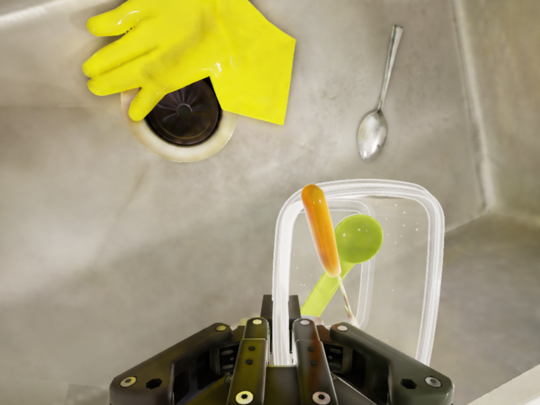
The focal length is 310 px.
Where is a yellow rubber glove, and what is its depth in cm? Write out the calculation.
Pixel: (187, 54)
Edges: (90, 57), (292, 63)
Size in pixels = sqrt((292 - 90)^2 + (63 - 57)^2) = 202 px
Physical size: about 20.0 cm
Distance = focal length * physical size / size in pixels = 310 * 20.0 / 202 = 30.7 cm
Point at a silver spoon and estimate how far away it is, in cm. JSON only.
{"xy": [373, 144], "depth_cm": 38.3}
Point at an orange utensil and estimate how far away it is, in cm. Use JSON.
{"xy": [328, 259], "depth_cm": 19.1}
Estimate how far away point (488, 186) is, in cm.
43.5
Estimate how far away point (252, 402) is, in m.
0.10
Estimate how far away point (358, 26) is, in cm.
35.7
